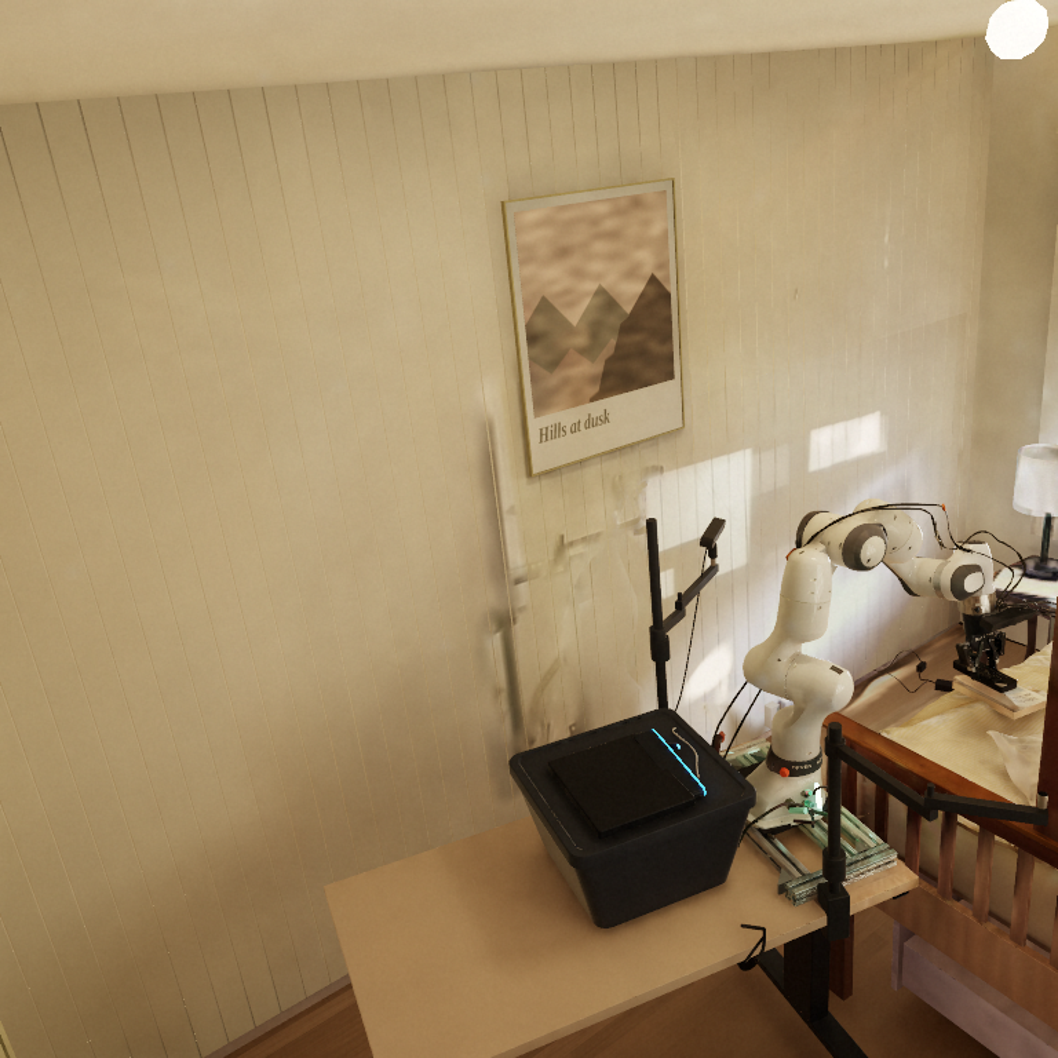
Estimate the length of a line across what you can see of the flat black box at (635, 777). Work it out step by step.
Real size ≈ 27.0 cm
Edge pixels: (571, 801), (682, 761)
Size in the image = sqrt((682 - 571)^2 + (801 - 761)^2) = 118 px
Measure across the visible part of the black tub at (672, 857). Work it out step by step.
Real size ≈ 46.1 cm
Edge pixels: (545, 848), (738, 772)
Size in the image = sqrt((738 - 545)^2 + (848 - 772)^2) = 207 px
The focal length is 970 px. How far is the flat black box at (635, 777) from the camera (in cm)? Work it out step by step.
Depth = focal length * real size / size in the image = 970 * 27.0 / 118 = 221.9 cm
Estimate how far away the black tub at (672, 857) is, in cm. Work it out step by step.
Depth = focal length * real size / size in the image = 970 * 46.1 / 207 = 216.0 cm
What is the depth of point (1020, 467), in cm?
383.6
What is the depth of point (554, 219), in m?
2.773
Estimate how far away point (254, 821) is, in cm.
269.9
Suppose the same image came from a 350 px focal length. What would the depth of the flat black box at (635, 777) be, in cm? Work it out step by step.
Depth = focal length * real size / size in the image = 350 * 27.0 / 118 = 80.1 cm
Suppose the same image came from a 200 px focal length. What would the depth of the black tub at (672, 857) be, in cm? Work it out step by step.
Depth = focal length * real size / size in the image = 200 * 46.1 / 207 = 44.5 cm
